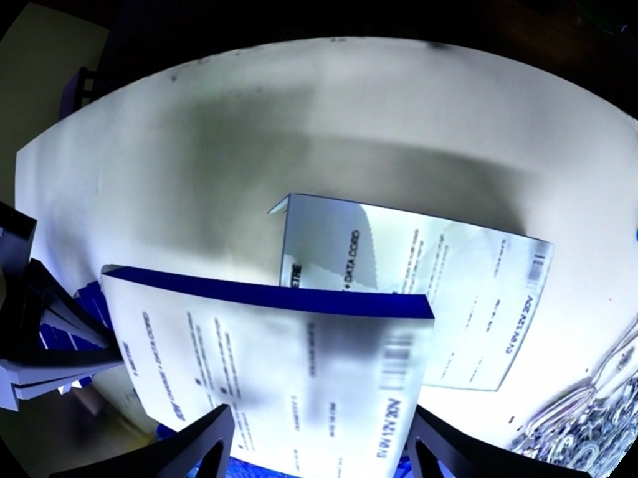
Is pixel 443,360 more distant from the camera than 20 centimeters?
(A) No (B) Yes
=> (A) No
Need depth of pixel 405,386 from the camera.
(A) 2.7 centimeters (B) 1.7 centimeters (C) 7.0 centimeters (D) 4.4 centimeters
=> (C) 7.0 centimeters
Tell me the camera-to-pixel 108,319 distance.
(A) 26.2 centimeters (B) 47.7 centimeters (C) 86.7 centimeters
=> (A) 26.2 centimeters
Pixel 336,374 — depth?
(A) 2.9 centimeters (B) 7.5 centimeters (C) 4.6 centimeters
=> (B) 7.5 centimeters
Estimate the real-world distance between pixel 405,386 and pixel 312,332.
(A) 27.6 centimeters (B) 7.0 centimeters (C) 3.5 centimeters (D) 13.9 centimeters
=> (C) 3.5 centimeters
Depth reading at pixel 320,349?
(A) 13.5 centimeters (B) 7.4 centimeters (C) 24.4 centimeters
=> (B) 7.4 centimeters
